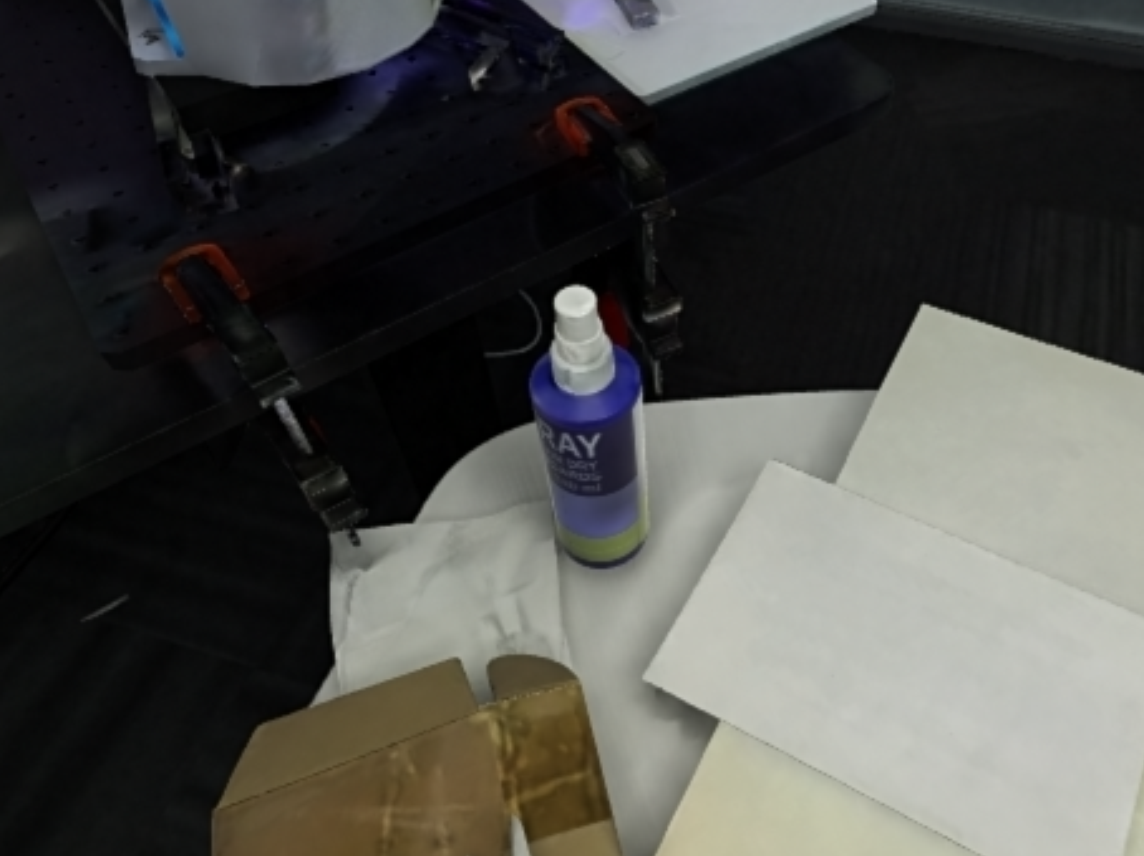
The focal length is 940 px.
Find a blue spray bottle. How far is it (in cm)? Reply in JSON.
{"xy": [583, 492], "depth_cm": 45.7}
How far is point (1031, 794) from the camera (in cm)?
40.5
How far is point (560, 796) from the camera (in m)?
0.384
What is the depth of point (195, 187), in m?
0.466
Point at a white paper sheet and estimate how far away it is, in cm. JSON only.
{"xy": [913, 713], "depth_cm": 42.7}
